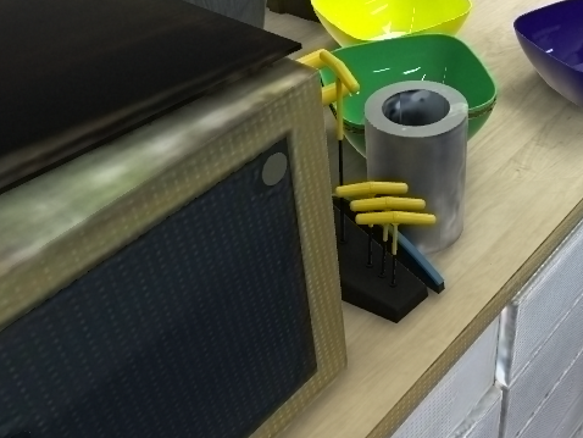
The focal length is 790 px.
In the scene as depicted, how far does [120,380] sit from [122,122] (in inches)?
6.41

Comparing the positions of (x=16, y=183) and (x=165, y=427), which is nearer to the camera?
(x=16, y=183)

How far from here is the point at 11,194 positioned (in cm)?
46.1

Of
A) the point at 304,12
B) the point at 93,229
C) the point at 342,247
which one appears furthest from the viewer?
the point at 304,12

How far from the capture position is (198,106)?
0.51m

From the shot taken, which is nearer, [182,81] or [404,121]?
[182,81]

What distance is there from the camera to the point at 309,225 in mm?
598

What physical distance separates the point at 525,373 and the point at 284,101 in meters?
0.60

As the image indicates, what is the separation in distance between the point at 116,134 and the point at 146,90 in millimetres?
49

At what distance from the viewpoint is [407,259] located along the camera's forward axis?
0.81m

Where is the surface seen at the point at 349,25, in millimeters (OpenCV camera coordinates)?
(90, -301, 1210)

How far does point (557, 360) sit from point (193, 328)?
27.04 inches

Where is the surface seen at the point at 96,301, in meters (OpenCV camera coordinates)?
(-0.113, 0.048, 0.467)

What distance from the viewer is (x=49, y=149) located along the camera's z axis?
0.48 meters

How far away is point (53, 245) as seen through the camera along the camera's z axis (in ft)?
1.40

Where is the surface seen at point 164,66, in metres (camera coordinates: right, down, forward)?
(-0.088, -0.106, 0.548)

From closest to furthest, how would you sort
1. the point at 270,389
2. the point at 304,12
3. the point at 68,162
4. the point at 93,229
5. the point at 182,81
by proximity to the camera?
the point at 93,229, the point at 68,162, the point at 182,81, the point at 270,389, the point at 304,12

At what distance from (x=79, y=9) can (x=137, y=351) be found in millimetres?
290

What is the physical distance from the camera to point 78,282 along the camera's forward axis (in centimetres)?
45.0

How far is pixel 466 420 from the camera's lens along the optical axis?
0.91m

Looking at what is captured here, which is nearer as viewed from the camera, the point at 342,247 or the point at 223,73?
the point at 223,73

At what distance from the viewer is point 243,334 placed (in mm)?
590

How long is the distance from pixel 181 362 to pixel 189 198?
0.13m
